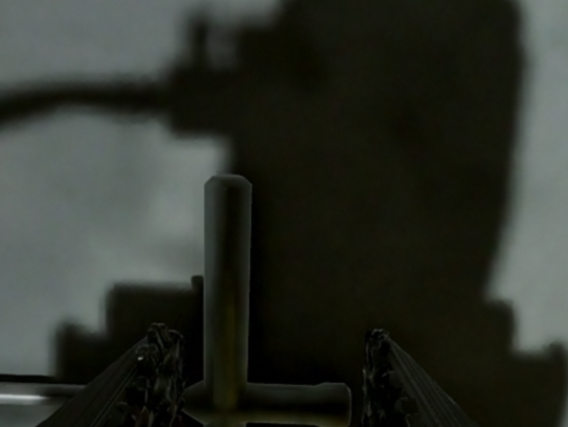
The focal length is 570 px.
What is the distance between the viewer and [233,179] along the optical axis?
101 millimetres

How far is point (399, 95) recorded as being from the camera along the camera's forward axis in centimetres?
10.4

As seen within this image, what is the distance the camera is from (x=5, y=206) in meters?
0.110

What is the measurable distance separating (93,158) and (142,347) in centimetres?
4.4

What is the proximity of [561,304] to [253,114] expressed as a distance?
72mm

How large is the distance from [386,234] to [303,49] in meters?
0.038

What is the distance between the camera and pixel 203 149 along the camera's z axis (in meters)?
0.107

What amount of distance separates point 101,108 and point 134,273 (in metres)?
0.032

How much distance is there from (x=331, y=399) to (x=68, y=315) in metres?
0.055

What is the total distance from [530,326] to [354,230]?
0.138 ft

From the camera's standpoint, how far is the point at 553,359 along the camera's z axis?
0.118 metres

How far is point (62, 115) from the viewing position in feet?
0.344

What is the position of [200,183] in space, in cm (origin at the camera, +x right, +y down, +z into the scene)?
(-1.6, -0.6, 10.8)

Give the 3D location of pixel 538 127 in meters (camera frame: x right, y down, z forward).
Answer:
(0.047, -0.016, 0.105)

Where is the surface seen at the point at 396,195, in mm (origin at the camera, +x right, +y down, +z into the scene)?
(22, -4, 109)

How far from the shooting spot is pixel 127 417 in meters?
0.067

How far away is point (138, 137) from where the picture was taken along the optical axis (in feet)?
0.348

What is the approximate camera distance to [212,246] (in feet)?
0.336
